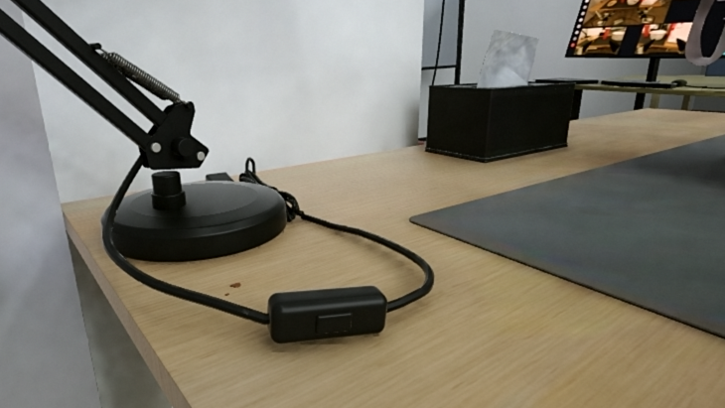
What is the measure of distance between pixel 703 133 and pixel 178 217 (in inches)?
36.63

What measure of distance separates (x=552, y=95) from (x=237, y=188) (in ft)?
1.629

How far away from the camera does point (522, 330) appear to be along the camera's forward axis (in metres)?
0.240

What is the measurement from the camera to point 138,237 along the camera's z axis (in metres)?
0.306

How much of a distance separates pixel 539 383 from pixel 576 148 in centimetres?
61.2

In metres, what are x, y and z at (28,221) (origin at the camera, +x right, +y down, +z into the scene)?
(-0.297, 0.016, 0.391)

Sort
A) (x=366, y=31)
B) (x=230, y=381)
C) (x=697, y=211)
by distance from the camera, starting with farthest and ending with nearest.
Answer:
(x=366, y=31) > (x=697, y=211) > (x=230, y=381)

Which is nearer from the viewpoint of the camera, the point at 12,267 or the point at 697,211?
the point at 12,267

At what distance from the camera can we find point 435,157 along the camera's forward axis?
66.9 centimetres

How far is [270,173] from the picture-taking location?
0.572 metres

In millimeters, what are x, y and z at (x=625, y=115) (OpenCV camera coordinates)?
(614, -208, 1156)

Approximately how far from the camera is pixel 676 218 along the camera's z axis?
1.330ft

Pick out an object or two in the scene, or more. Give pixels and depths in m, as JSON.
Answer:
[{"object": "black power cord", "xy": [293, 311], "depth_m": 0.209}, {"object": "tissue sheet", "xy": [507, 59], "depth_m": 0.716}, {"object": "black tissue box", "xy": [474, 110], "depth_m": 0.626}, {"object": "grey desk mat", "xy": [622, 234], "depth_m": 0.367}]

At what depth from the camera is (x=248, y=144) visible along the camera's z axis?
0.574m

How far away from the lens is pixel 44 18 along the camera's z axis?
0.261 metres

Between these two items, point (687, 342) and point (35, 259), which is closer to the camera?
point (687, 342)

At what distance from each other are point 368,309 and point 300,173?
37.0 cm

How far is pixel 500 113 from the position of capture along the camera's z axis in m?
0.624
